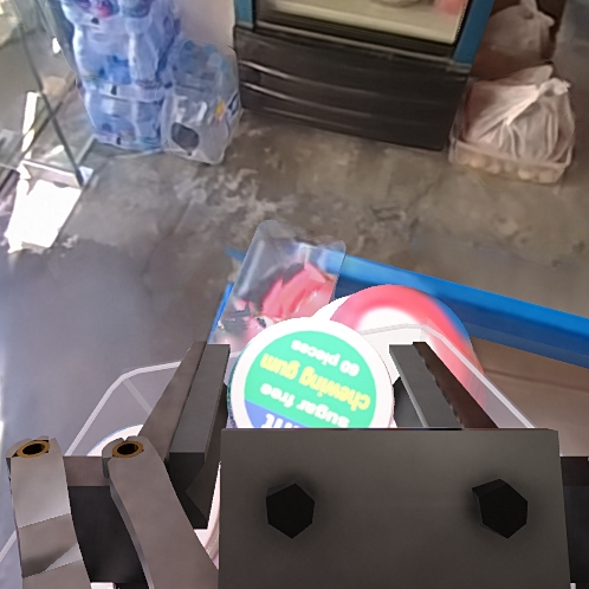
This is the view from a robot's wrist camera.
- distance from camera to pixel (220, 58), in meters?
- roughly 1.406 meters
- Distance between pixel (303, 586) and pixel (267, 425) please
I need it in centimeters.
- roughly 12.7 centimeters
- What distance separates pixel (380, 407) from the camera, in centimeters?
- roughly 17.3 centimeters
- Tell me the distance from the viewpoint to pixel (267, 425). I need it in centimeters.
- roughly 17.0 centimeters
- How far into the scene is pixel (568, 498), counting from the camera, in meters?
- roughly 0.111 meters
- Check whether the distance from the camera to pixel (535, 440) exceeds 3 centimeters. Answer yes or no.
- yes
